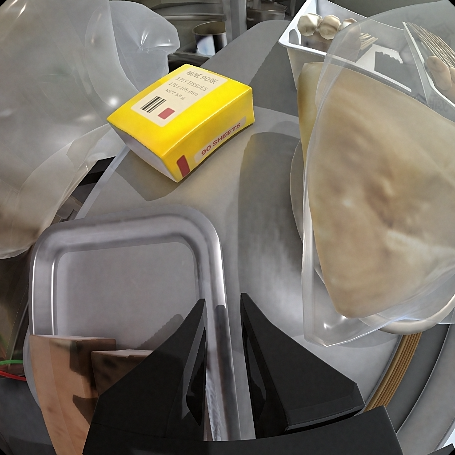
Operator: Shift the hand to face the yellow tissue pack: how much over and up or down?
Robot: Left by 2.8 centimeters and up by 11.2 centimeters.
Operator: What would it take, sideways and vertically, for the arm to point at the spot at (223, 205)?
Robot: Right by 0.2 centimeters and up by 2.3 centimeters.
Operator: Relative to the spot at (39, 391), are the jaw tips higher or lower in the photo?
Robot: Higher.
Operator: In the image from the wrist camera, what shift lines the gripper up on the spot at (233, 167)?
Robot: Right by 1.1 centimeters and up by 5.1 centimeters.
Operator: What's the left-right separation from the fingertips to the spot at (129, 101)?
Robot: Left by 8.6 centimeters.
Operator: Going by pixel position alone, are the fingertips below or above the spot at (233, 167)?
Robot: Below.
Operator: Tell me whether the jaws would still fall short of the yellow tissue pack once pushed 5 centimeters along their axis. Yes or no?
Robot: Yes.
